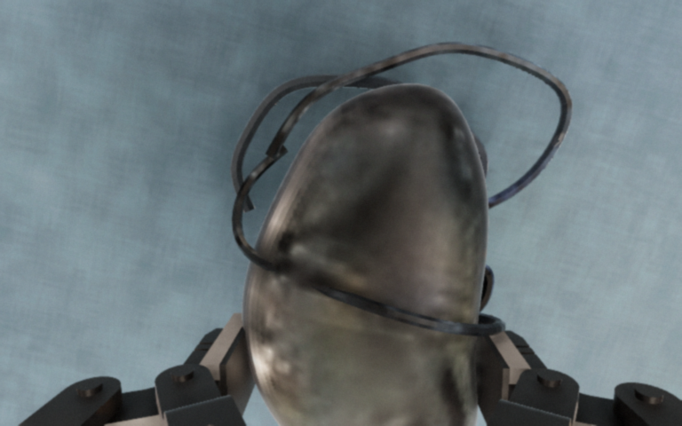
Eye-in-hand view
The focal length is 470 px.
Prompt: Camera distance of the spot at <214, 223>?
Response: The depth is 19.6 centimetres.

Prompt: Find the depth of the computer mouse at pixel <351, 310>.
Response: Maybe 11.7 centimetres.

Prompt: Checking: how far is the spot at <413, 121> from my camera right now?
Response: I'd say 11.6 centimetres.

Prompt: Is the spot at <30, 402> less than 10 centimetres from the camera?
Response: No.

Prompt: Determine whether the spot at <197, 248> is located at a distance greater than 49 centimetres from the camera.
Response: No.

